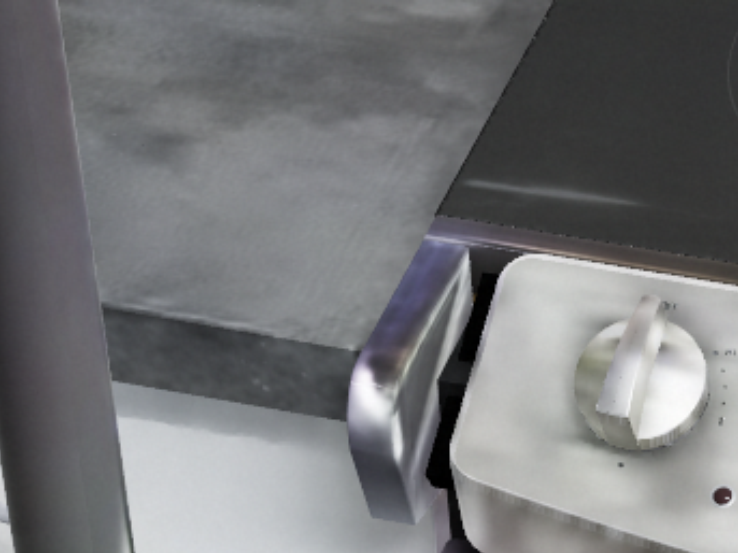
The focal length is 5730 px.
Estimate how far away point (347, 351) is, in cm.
219.7
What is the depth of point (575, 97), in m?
2.30
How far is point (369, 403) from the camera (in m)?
2.18
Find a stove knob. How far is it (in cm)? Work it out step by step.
Pixel: (627, 392)
Edges: (589, 427), (693, 340)
Apparent size = √((693 − 589)² + (427 − 340)²) = 136 px
True size ≈ 5.2 cm
Depth = focal length × true size / apparent size = 5730 × 5.2 / 136 = 219.1 cm
